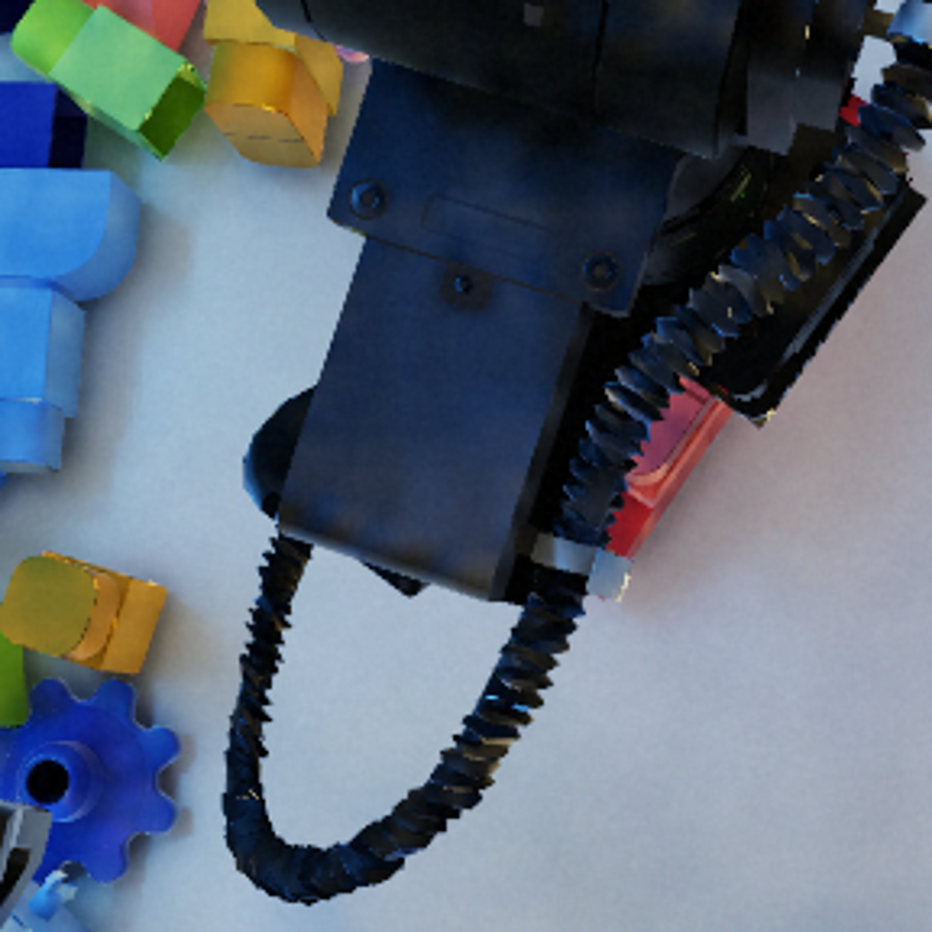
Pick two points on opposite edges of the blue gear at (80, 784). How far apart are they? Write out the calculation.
True span ≈ 5.4 cm
Edges: (80, 699), (80, 864)
Apparent span = 864 - 699 = 165 px
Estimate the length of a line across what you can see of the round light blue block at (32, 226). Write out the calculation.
True span ≈ 4.1 cm
Edges: (28, 287), (36, 168)
Apparent span = √((36 - 28)² + (287 - 168)²) = 119 px
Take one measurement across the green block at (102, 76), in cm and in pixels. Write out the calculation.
True span ≈ 3.3 cm
Edges: (81, 108), (135, 27)
Apparent span = √((135 - 81)² + (108 - 27)²) = 97 px
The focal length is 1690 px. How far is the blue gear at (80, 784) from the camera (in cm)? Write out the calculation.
Depth = focal length · true span / apparent span = 1690 · 5.4 / 165 = 55.3 cm
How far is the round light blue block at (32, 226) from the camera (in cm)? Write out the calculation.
Depth = focal length · true span / apparent span = 1690 · 4.1 / 119 = 58.2 cm
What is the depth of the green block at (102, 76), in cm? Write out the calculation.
Depth = focal length · true span / apparent span = 1690 · 3.3 / 97 = 57.5 cm
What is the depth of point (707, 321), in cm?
23.4
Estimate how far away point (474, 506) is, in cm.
25.9
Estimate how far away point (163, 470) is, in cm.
58.3
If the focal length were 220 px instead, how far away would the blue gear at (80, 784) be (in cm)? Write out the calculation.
Depth = focal length · true span / apparent span = 220 · 5.4 / 165 = 7.2 cm
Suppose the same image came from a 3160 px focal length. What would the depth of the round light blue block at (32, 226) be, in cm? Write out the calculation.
Depth = focal length · true span / apparent span = 3160 · 4.1 / 119 = 108.9 cm
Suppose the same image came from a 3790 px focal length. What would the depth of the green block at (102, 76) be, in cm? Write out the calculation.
Depth = focal length · true span / apparent span = 3790 · 3.3 / 97 = 128.9 cm
